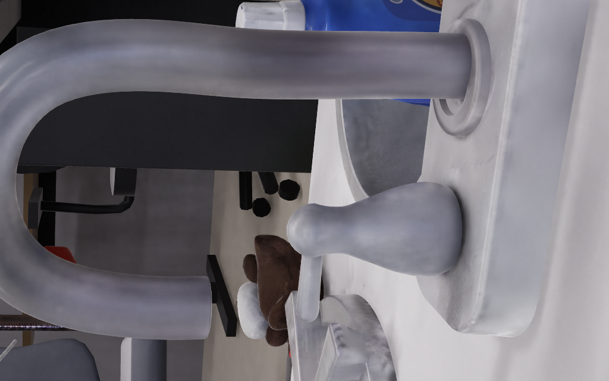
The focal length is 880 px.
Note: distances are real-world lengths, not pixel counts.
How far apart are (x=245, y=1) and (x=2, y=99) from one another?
1.48 meters

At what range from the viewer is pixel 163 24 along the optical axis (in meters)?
0.23

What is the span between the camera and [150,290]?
0.26 metres

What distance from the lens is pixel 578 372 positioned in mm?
230

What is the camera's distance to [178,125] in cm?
70.1

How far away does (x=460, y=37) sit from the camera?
250mm

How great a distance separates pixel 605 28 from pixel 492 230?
61 mm

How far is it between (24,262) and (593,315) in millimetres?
155

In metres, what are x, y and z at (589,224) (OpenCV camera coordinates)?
(0.074, 0.009, 0.228)

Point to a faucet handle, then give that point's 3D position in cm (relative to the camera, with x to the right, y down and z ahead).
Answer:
(414, 217), at (3.2, 0.8, 25.6)

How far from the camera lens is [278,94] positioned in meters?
0.24

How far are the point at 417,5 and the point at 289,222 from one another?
0.474 ft

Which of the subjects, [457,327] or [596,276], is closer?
[596,276]

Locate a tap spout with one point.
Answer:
(315,71)

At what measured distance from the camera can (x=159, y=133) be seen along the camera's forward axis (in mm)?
699

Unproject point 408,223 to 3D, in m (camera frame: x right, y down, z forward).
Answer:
(0.030, 0.010, 0.255)

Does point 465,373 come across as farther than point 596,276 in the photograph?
Yes

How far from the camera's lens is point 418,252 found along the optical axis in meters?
0.26

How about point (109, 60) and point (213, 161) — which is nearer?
point (109, 60)
